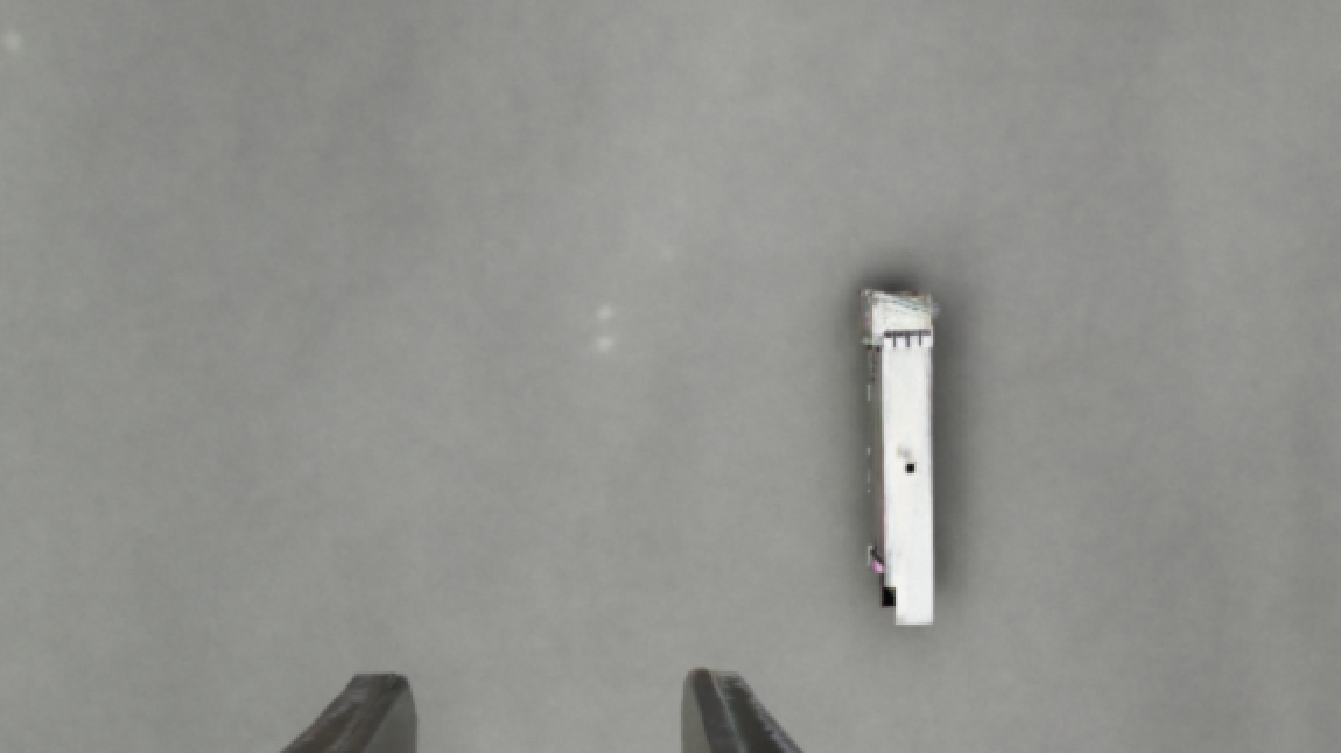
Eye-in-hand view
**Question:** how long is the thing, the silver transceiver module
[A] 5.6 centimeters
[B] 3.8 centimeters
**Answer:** [A]

